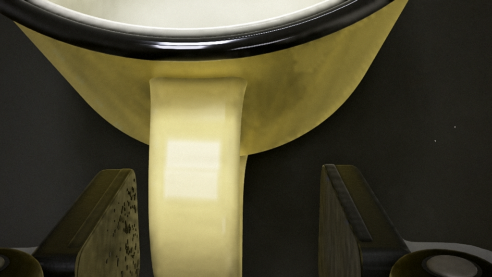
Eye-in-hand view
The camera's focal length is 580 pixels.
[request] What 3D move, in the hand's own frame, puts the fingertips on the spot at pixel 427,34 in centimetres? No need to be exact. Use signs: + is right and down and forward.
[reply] +6, -3, +7
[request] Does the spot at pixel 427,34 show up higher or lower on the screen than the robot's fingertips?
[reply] higher
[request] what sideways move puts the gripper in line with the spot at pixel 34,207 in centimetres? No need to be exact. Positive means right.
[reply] -5
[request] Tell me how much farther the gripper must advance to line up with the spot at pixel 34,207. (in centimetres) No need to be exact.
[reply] 5
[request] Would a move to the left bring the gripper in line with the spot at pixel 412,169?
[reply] no
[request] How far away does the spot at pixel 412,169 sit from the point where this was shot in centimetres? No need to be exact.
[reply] 16
